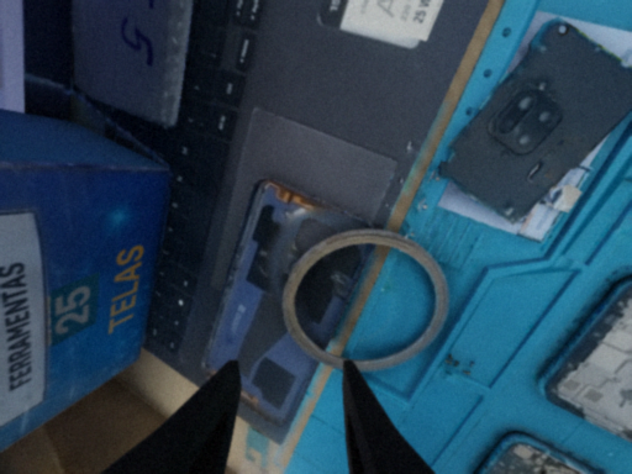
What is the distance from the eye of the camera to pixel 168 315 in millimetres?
206

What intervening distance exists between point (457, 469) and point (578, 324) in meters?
0.12

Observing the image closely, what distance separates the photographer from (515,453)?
140 millimetres

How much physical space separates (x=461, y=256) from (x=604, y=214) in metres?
0.06

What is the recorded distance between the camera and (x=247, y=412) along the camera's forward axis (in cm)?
19.7

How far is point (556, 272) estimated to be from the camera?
0.391 feet

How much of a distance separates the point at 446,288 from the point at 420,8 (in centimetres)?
12.9

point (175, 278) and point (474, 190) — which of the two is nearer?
point (474, 190)

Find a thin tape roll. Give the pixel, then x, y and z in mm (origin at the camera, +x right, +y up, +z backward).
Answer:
[312, 351], at (-2, -67, -151)

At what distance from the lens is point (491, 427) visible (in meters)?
0.15

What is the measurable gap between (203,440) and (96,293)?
0.14 metres

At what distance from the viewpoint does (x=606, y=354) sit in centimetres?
12.0

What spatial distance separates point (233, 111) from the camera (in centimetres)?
15.0

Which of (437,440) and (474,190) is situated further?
(437,440)

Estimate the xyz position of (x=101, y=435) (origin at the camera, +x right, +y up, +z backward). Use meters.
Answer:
(-0.190, -0.176, -0.229)

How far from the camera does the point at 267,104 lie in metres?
0.14

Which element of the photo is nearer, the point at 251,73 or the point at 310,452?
the point at 251,73

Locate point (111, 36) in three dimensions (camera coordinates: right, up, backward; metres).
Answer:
(-0.124, 0.121, -0.156)
